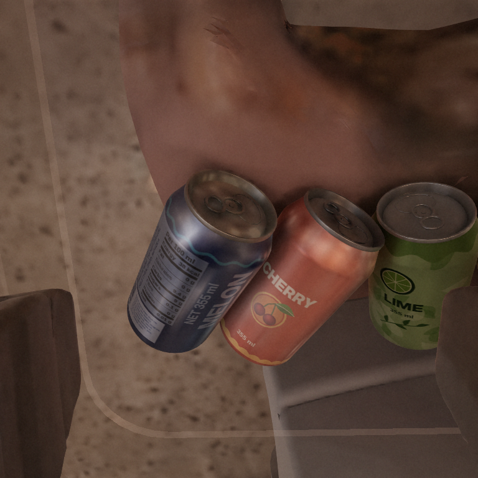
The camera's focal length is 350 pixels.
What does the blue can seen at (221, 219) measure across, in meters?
0.061 meters.
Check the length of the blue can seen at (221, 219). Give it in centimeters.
12.5 centimeters.
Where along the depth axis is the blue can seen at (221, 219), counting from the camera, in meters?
0.180 meters.
